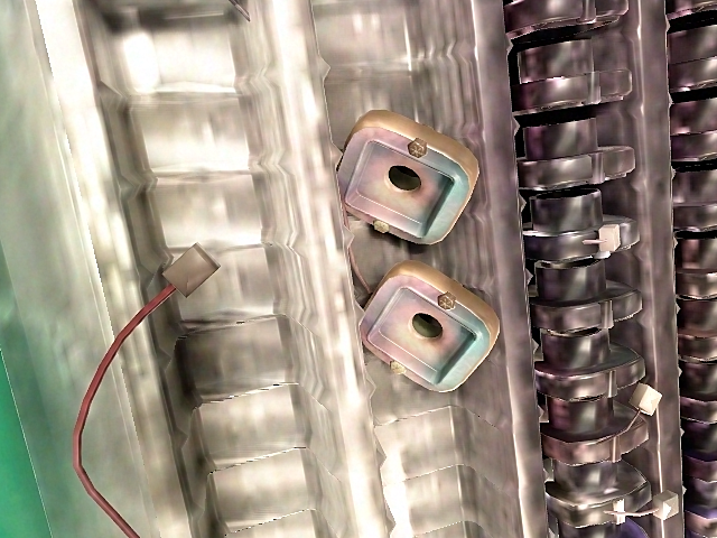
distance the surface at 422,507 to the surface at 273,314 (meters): 0.06
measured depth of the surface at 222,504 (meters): 0.14
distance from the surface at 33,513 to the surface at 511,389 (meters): 0.11
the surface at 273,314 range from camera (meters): 0.13
